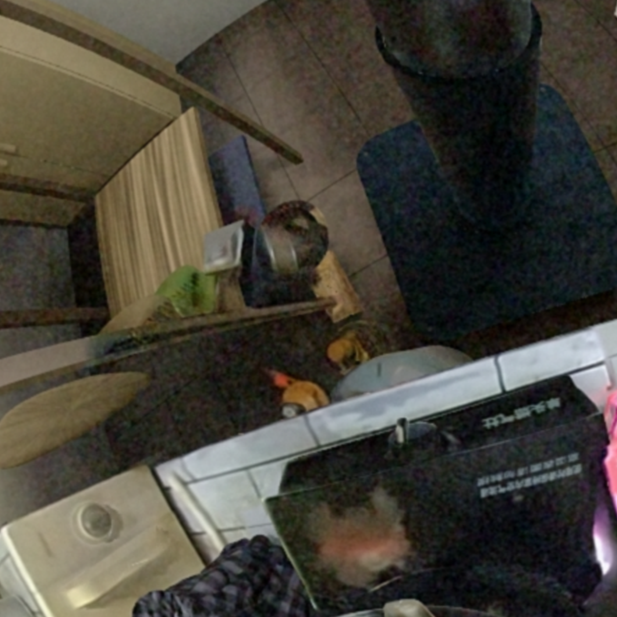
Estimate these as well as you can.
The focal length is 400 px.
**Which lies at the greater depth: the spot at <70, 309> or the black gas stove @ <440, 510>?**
The spot at <70, 309>.

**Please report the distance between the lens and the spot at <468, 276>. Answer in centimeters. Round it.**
81 cm.

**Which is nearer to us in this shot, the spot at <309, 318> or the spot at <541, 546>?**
The spot at <541, 546>.

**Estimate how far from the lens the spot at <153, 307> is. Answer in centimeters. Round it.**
74 cm.

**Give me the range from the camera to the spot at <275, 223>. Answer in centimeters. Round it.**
95 cm.

